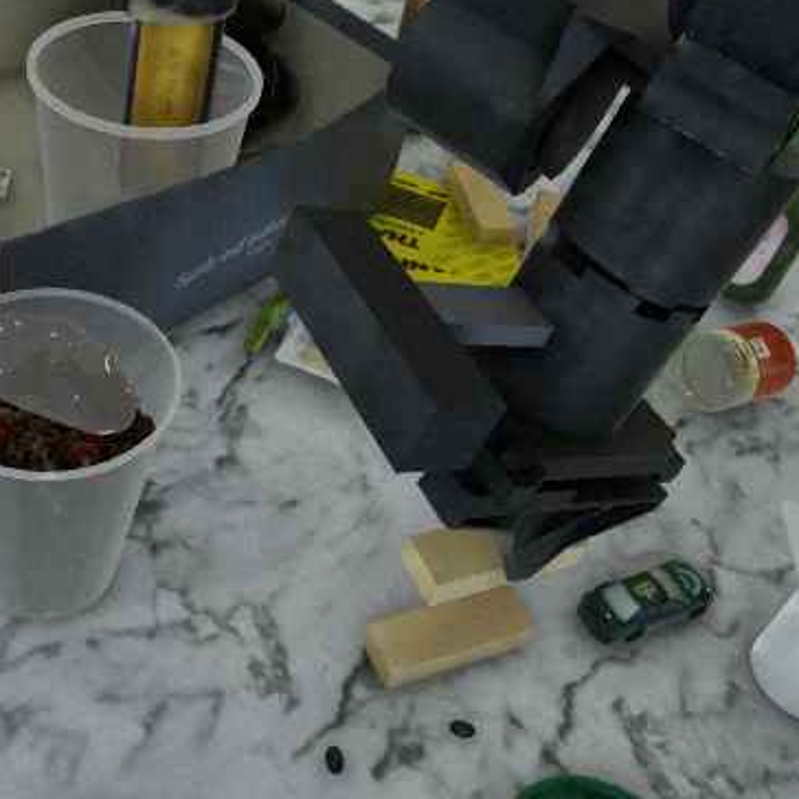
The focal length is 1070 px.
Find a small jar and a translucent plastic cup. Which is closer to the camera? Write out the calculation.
Small jar: at (729, 365), depth ≈ 59.3 cm
Translucent plastic cup: at (82, 527), depth ≈ 40.8 cm
Compare the depths: 40.8 < 59.3
Closer: translucent plastic cup
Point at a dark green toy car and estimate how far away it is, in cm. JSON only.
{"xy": [642, 591], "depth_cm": 49.9}
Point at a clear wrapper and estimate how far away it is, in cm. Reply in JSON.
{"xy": [58, 380], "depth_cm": 42.1}
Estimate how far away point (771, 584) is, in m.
0.54
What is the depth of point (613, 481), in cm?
38.2
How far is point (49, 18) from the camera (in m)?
0.77
